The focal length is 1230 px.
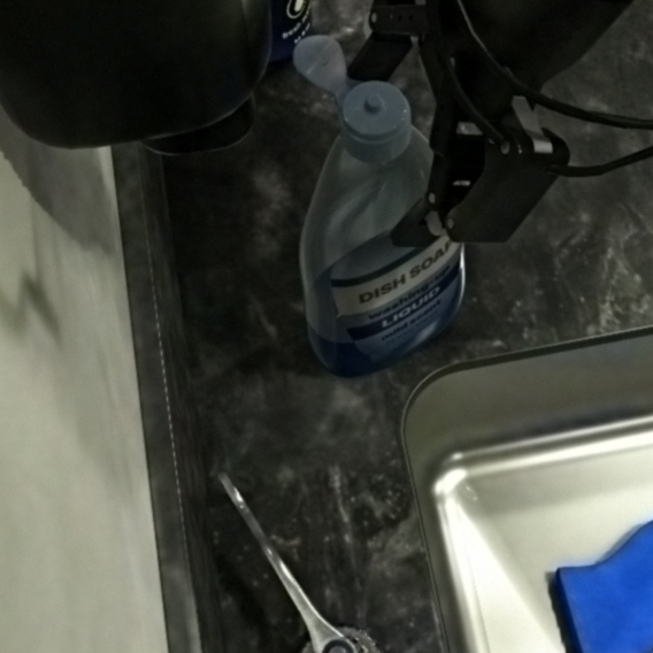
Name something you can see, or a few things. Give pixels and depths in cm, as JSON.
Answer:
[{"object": "clear bottle", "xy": [379, 296], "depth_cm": 64.4}, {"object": "blue sponge", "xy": [602, 621], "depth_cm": 80.2}, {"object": "faucet handle", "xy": [343, 651], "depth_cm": 61.7}]

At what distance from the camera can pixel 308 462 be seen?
0.726 metres

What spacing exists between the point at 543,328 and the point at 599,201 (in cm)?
9.6

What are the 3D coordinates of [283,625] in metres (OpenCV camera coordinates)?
(-0.024, 0.166, 0.689)

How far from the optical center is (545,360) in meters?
0.768

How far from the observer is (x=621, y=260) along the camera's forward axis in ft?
2.502

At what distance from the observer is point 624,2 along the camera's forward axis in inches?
18.17

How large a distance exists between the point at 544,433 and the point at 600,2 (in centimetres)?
45.4

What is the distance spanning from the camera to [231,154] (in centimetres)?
81.3

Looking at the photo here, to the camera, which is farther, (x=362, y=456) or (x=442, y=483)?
(x=442, y=483)

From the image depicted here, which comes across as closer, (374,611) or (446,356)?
(374,611)

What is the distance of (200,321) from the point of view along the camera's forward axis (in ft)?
2.516

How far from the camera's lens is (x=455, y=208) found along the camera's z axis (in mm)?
517

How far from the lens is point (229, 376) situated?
751 mm

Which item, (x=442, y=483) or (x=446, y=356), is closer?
(x=446, y=356)

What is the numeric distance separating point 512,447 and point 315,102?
0.899 ft

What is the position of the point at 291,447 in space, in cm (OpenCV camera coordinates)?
(-2.1, 7.1, 73.0)

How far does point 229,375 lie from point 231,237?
94 mm
